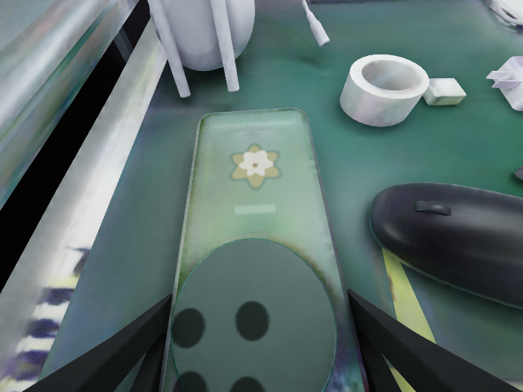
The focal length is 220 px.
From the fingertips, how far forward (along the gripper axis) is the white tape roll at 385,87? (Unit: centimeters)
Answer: 13.2
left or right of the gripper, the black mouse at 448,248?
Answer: right
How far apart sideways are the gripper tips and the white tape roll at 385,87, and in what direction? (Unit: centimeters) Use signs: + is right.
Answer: +11.1
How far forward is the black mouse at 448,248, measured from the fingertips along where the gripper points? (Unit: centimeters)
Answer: 1.2
